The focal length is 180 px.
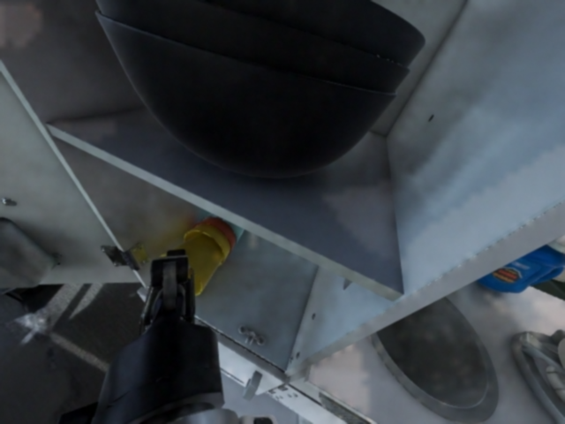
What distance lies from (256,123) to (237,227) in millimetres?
275

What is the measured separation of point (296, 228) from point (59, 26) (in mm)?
188

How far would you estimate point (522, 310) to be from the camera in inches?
11.55

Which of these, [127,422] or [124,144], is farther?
[124,144]

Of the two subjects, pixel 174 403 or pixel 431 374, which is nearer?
pixel 174 403

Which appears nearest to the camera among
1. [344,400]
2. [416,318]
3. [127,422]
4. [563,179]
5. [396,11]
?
[563,179]

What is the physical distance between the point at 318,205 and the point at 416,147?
0.102m

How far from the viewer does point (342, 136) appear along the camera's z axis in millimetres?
90

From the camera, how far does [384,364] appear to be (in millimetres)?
198

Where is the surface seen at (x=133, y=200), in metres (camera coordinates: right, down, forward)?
(-0.165, -0.012, 0.202)

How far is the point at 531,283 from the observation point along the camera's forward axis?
288mm

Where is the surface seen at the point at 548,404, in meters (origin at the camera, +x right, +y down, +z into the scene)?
(0.289, 0.208, 0.198)

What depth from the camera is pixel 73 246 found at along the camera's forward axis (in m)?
0.215

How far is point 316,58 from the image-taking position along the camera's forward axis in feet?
0.195

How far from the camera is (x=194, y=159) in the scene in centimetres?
12.7

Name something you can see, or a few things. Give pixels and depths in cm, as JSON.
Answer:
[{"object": "orange cup", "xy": [210, 220], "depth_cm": 30.7}, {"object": "black bowl", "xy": [296, 50], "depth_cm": 5.7}]

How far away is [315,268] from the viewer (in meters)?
0.370

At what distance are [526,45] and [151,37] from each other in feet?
0.487
